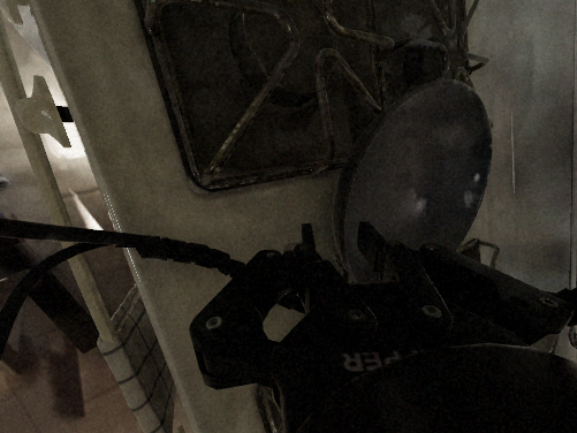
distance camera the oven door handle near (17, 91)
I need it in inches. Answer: 9.0 in
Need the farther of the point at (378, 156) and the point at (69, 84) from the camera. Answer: the point at (378, 156)
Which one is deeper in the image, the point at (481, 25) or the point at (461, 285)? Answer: the point at (481, 25)
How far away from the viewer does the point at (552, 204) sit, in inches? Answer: 13.5 in
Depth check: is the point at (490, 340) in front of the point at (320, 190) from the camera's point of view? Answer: yes
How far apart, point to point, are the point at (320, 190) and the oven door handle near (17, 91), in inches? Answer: 11.6 in
